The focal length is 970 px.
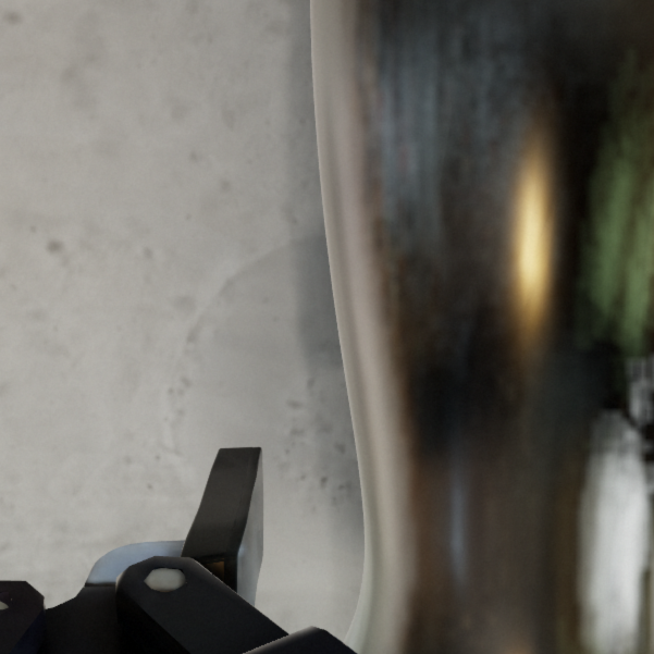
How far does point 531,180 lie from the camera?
13.3cm

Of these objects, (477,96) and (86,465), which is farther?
(86,465)

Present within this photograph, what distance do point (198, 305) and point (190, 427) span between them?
2.7 centimetres

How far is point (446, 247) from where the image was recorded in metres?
0.140

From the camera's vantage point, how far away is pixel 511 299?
138 millimetres

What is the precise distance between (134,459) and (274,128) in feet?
0.258

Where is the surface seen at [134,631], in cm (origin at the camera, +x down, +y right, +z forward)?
(3.4, -2.1, 10.7)

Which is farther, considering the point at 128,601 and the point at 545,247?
the point at 545,247

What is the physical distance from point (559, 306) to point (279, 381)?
0.092m

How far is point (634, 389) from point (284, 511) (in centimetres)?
10.3

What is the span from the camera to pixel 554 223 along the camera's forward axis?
0.438 feet

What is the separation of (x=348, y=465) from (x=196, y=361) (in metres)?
0.041

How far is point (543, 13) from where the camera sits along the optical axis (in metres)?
0.128

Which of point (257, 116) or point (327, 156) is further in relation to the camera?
point (257, 116)

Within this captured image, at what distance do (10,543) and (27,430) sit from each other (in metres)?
0.027

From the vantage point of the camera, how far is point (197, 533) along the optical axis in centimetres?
12.7

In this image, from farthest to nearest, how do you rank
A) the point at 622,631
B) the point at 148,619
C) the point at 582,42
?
the point at 622,631 > the point at 582,42 > the point at 148,619

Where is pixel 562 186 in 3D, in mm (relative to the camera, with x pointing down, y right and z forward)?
(-19, 32, 132)

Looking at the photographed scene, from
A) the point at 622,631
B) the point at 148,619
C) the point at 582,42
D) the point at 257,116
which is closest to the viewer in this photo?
the point at 148,619

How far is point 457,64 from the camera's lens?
133 millimetres

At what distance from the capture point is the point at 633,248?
13.3 cm

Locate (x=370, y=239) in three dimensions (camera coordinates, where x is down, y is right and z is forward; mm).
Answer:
(-13, 7, 150)

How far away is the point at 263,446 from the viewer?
0.715 ft
